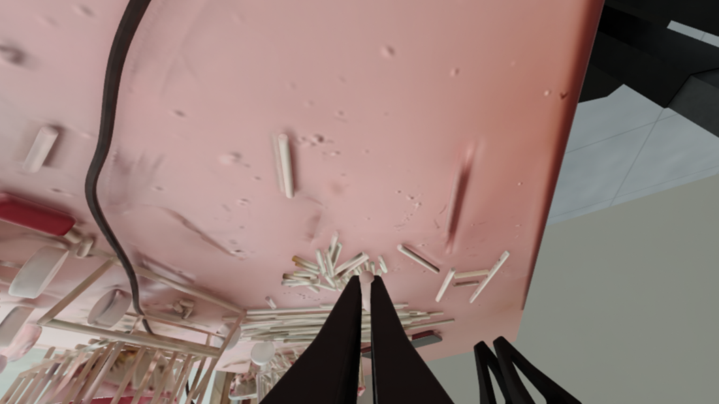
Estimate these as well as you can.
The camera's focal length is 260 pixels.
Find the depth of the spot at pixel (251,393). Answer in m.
0.422 meters from the camera.
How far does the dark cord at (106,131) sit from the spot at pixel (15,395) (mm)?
~294 millimeters
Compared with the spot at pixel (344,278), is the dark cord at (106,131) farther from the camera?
no
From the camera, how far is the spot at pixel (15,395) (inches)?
9.4 inches from the camera.
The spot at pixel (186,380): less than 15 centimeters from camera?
no
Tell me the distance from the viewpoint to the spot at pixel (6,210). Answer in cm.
Roughly 14.6 centimeters.
